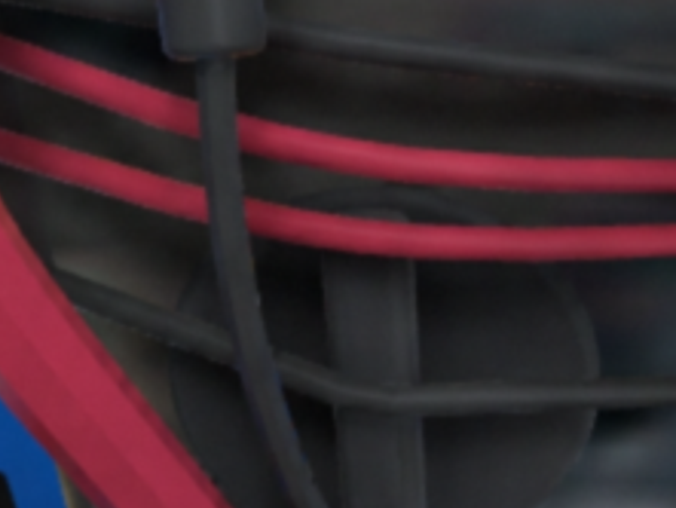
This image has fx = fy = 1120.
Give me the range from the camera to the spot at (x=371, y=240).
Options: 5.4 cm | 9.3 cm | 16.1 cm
9.3 cm

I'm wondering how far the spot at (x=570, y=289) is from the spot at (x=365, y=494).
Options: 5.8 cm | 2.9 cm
2.9 cm

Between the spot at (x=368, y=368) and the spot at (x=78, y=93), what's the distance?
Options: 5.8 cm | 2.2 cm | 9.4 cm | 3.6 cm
3.6 cm

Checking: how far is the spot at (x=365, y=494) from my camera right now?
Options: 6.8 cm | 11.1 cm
11.1 cm

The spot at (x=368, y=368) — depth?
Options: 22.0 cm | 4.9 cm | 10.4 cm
10.4 cm

